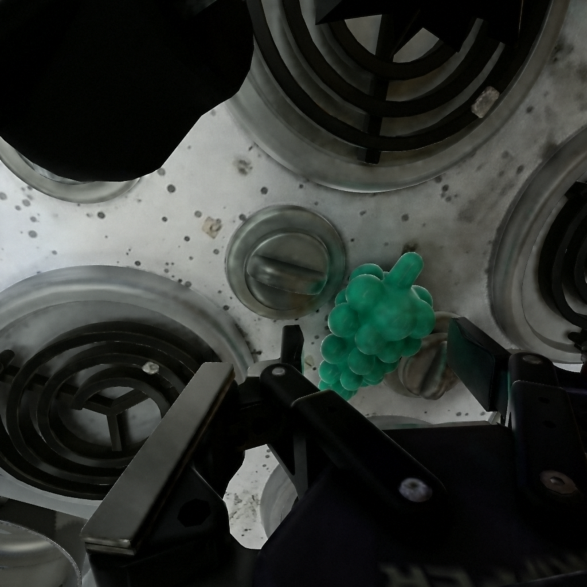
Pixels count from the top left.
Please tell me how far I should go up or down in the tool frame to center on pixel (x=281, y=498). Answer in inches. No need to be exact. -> Go 4 inches down.
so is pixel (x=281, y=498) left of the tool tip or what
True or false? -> true
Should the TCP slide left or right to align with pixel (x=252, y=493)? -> Confirmed: left.
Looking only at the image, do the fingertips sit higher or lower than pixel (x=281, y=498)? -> The fingertips are higher in the image.
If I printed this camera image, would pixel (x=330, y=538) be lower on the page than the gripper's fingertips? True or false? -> True.
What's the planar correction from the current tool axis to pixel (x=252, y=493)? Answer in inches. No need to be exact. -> Shift 2 inches left and 5 inches down.
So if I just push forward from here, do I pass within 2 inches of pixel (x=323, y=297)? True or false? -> true
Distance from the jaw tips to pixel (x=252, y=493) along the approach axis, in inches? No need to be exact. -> I'd say 1 inch.
